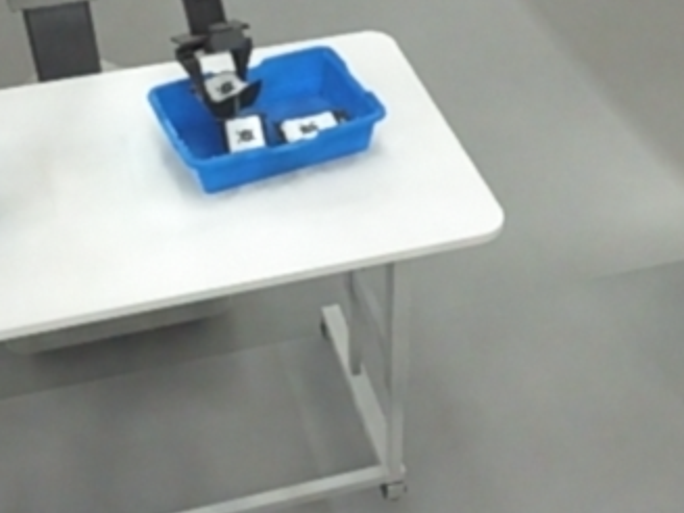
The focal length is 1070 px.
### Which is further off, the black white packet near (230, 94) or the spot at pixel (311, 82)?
spot at pixel (311, 82)

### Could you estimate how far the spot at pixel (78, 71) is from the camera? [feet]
7

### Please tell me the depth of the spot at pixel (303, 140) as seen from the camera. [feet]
5

